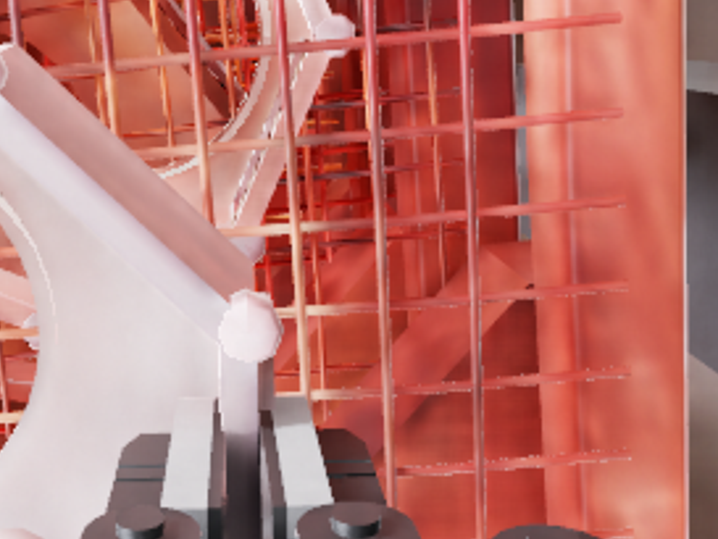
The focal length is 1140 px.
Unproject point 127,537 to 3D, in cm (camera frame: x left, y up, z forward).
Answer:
(2.3, -2.7, 11.2)

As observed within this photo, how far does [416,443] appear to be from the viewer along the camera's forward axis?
24.8cm

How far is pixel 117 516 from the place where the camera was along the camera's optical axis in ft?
0.37

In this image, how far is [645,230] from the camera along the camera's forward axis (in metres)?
0.22

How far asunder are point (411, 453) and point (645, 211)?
0.233ft

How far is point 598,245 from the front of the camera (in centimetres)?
21.9

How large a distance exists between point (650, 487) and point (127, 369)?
11.0 cm

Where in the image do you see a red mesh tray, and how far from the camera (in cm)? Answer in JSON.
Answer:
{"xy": [593, 387], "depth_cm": 22.5}

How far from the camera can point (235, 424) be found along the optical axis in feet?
0.47

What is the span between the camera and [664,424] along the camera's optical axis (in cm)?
22.9

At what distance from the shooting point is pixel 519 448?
25.2 centimetres

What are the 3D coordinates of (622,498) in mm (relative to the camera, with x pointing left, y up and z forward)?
(-50, -44, 231)

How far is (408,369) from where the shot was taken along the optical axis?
0.27 metres
